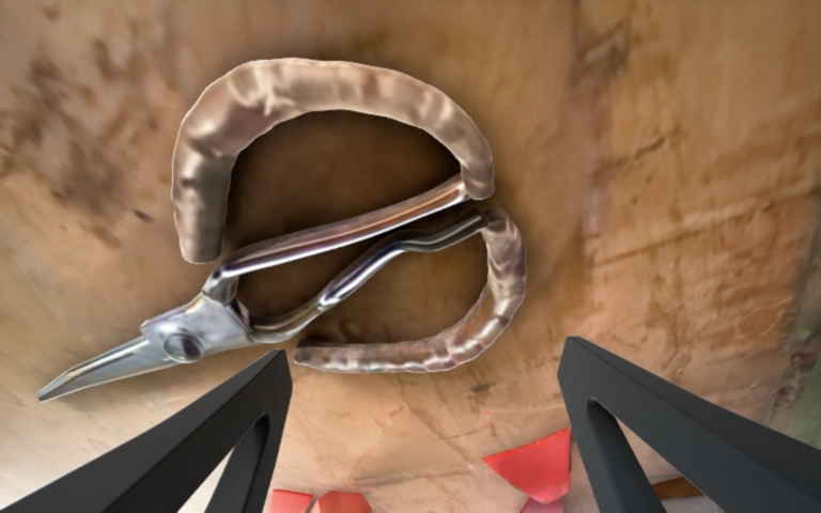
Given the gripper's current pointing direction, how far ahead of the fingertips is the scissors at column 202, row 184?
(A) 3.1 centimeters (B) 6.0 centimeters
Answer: A
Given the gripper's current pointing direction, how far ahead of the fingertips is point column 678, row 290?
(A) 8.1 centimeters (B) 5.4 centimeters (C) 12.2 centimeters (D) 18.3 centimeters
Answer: B
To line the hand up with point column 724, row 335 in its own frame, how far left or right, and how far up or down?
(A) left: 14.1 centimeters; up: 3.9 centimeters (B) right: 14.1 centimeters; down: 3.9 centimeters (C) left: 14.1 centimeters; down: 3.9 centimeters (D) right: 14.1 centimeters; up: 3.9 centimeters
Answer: B
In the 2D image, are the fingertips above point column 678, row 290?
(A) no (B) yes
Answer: A
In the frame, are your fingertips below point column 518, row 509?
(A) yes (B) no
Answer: B
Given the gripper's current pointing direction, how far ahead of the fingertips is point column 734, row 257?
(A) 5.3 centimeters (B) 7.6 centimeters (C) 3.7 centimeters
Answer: A
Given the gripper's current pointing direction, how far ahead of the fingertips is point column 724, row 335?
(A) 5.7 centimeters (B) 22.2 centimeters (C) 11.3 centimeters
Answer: A
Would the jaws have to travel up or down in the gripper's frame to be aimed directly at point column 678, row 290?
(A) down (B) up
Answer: A
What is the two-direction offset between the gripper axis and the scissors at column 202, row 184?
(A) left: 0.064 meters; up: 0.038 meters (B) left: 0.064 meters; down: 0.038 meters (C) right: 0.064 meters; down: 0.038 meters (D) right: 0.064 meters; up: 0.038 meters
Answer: A
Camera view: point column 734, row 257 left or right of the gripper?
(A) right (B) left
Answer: A
